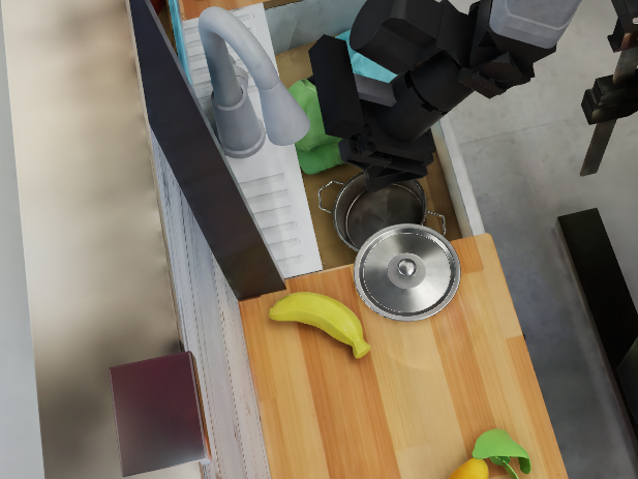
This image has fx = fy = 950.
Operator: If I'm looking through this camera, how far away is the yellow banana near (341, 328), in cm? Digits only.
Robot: 84.3
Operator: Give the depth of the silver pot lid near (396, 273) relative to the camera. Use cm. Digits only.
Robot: 88.5
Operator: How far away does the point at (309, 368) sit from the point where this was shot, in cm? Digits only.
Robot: 85.9
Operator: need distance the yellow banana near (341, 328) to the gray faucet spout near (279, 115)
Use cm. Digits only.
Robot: 19.6
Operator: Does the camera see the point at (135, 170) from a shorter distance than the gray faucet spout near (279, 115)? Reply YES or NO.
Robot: YES.
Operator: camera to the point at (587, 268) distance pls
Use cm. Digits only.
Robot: 144.2
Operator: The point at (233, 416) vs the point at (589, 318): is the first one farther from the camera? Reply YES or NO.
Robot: NO.
